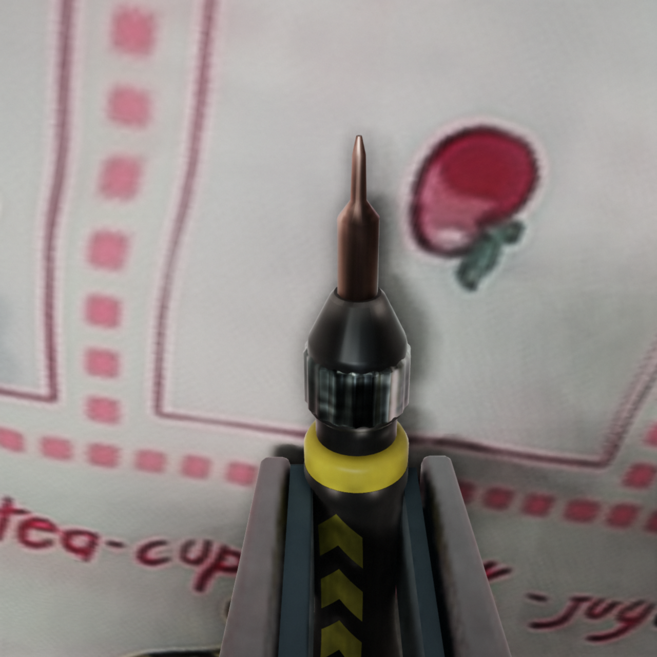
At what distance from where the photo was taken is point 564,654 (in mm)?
135

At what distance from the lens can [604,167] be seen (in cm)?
9.0

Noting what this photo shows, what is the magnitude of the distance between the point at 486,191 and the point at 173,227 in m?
0.04

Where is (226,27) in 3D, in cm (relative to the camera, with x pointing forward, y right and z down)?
(8.1, -1.1, -3.1)

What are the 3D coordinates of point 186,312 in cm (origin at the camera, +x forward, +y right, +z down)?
(9.4, -1.7, -0.2)

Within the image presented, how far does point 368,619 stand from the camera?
0.351ft

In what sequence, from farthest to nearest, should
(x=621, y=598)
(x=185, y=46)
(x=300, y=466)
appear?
(x=621, y=598) > (x=300, y=466) > (x=185, y=46)

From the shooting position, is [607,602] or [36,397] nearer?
[36,397]

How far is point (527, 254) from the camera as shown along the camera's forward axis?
96 mm

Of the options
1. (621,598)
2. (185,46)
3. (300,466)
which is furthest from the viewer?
(621,598)

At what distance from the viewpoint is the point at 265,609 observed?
0.266 ft

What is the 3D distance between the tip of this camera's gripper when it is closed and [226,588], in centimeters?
2.9

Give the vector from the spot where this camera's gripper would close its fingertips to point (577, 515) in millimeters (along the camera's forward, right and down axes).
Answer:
(10, 34, 2)

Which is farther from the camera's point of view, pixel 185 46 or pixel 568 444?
pixel 568 444

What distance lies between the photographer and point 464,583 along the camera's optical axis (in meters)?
0.08

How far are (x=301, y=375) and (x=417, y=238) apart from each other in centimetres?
2.3

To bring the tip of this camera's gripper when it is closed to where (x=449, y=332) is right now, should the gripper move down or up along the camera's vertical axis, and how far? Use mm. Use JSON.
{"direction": "up", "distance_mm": 26}

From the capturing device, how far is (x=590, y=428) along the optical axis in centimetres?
10.9

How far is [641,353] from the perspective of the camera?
0.334ft

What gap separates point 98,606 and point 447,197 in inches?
3.43

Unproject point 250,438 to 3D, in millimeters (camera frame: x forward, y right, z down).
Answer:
(106, -11, 15)

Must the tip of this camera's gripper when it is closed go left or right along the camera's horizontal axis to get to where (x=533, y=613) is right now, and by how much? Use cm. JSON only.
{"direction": "right", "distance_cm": 3.1}

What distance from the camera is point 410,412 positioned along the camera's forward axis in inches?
4.21

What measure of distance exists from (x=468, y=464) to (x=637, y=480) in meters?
0.03

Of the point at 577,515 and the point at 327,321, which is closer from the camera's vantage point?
the point at 327,321

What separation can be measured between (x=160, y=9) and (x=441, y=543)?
6.6cm

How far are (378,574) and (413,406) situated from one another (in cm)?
2.3
